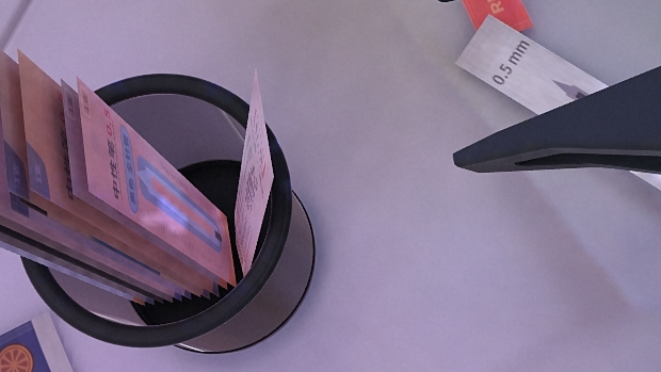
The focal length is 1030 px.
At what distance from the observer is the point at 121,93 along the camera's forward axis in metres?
0.351

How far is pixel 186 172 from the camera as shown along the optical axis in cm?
44.7

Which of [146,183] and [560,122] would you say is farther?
[146,183]

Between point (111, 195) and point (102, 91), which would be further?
point (102, 91)

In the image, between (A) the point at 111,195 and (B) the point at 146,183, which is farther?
(B) the point at 146,183

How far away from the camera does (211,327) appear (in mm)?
330

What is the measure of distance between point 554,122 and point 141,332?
0.158 metres

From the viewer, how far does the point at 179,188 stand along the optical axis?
1.164 feet

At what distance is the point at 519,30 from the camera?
0.446 meters

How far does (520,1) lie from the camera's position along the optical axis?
17.69 inches

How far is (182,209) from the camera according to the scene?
0.350 m

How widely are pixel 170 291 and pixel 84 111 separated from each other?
15.9 cm

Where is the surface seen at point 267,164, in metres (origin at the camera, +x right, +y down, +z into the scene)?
(-0.017, -0.006, 0.285)

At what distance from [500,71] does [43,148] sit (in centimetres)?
23.7

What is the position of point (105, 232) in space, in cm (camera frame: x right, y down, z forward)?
(-6.5, 1.3, 30.3)

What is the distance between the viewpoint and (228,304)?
12.98 inches

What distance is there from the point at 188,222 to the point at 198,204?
26 mm
